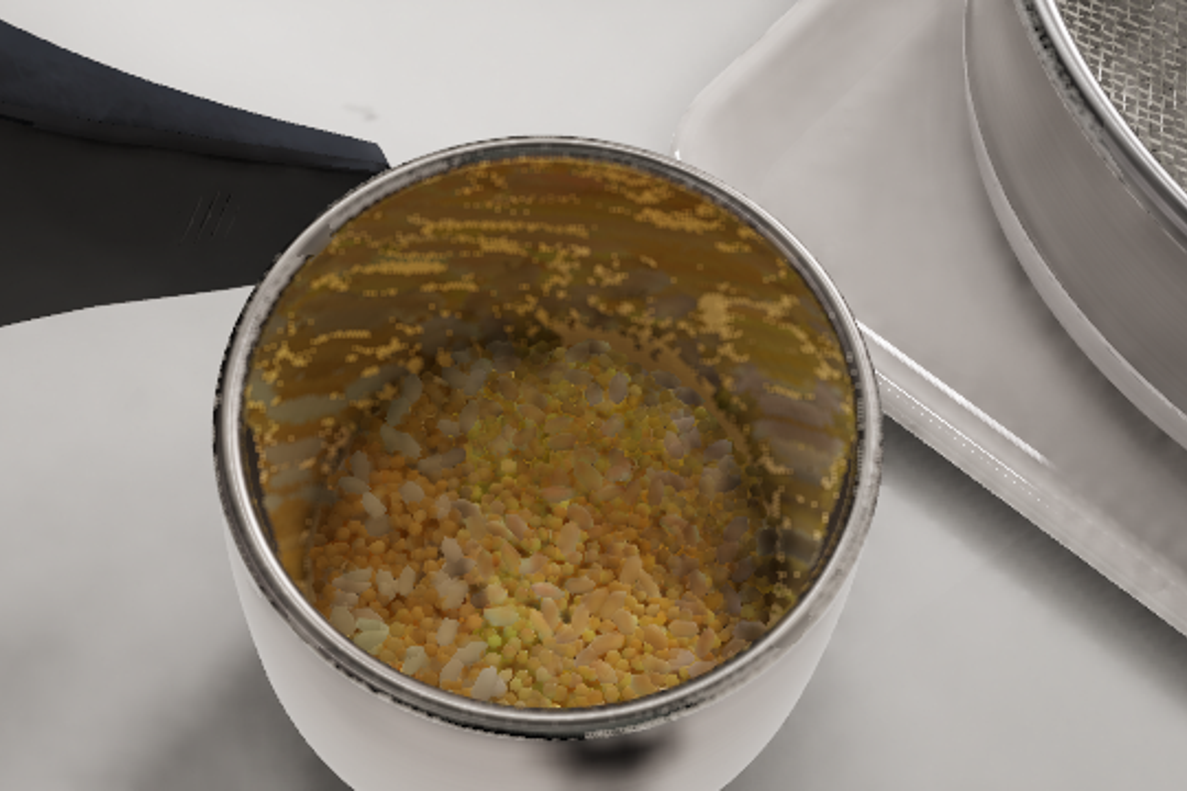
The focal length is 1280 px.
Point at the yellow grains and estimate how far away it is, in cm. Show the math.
Position in the image: (546, 556)
Edges: (481, 496), (610, 593)
Size in the image = √((610 - 481)² + (593 - 496)²) = 161 px
Actual size ≈ 2.1 cm
Distance from the camera = focal length × actual size / size in the image = 1280 × 2.1 / 161 = 16.7 cm
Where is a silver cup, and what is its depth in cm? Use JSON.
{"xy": [515, 229], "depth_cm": 15.6}
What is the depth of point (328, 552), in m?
0.163
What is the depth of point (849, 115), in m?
0.246
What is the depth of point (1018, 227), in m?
0.222
